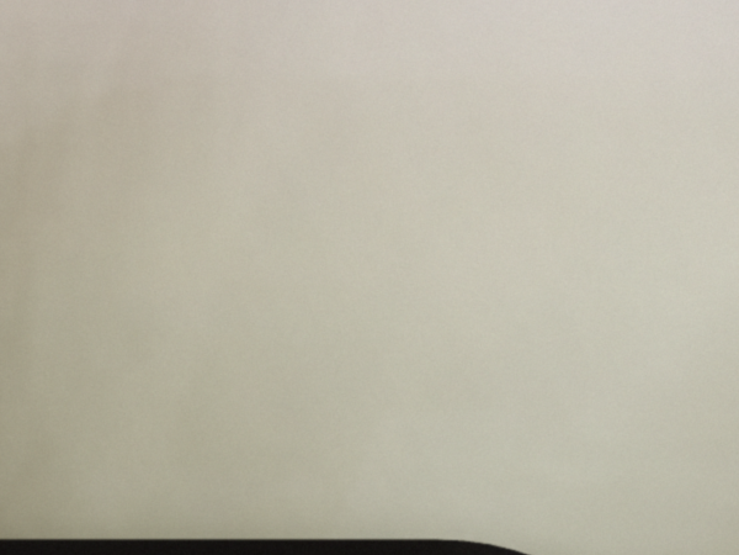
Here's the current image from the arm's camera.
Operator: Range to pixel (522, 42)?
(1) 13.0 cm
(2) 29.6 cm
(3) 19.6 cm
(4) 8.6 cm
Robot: (4)
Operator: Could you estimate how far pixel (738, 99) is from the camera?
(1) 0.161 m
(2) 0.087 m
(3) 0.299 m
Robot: (2)
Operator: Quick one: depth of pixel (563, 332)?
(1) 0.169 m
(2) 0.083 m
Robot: (2)
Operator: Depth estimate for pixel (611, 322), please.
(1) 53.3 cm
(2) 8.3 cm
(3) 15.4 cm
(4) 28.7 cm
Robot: (2)
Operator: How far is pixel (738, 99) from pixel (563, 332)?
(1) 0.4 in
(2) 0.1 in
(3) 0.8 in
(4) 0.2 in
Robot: (3)
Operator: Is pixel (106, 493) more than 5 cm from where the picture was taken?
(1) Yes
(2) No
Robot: (1)
